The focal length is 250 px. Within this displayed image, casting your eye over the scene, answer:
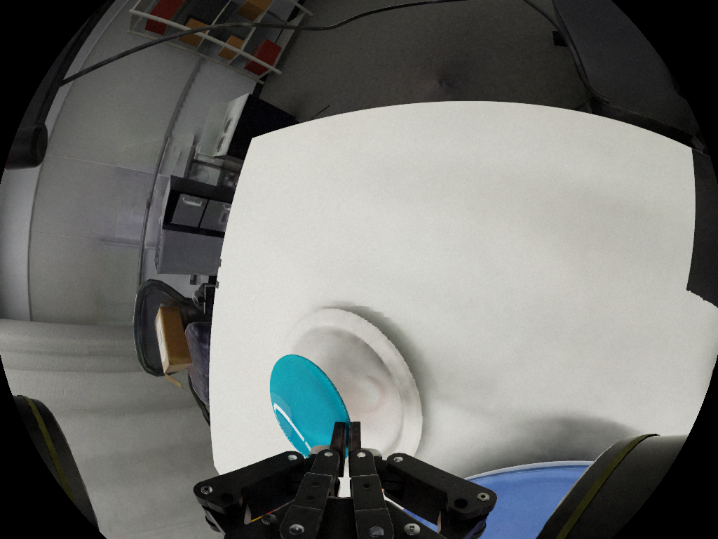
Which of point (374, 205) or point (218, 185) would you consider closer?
point (374, 205)

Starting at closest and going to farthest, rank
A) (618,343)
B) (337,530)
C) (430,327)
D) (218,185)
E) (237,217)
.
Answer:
1. (337,530)
2. (618,343)
3. (430,327)
4. (237,217)
5. (218,185)

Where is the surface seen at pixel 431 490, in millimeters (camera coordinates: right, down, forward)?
(31, 96, 78)

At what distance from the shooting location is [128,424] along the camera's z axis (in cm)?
68.8

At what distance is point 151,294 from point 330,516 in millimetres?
1329

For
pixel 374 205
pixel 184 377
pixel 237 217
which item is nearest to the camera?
pixel 374 205

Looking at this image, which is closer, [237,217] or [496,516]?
[496,516]

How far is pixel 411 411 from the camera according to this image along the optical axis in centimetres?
16.4

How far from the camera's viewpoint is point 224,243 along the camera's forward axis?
437mm

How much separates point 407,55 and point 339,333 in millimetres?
1604

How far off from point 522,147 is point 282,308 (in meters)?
0.29

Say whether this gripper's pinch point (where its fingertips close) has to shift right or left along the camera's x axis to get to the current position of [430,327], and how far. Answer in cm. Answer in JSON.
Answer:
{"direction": "right", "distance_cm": 6.0}

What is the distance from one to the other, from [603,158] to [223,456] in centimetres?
84.0

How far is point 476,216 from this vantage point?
16.5 cm

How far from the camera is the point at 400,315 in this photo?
198 mm

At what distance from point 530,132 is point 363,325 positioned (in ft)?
0.65

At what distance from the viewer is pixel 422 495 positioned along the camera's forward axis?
0.264 ft

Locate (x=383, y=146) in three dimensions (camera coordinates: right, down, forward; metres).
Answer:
(0.023, -0.116, 0.220)

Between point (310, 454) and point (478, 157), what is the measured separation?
22.5 centimetres

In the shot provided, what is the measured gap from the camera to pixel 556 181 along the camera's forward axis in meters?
0.13

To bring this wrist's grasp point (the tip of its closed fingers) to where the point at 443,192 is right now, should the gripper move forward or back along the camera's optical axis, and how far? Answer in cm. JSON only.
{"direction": "forward", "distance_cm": 3.2}

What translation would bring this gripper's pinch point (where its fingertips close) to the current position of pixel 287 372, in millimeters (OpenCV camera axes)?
(-53, -25, 45)

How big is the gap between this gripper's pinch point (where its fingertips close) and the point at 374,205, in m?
0.18

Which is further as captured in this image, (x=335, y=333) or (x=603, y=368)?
(x=335, y=333)

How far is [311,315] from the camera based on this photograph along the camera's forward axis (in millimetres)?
237

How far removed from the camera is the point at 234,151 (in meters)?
1.24

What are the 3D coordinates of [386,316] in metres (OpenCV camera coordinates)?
(0.023, 0.038, 0.206)
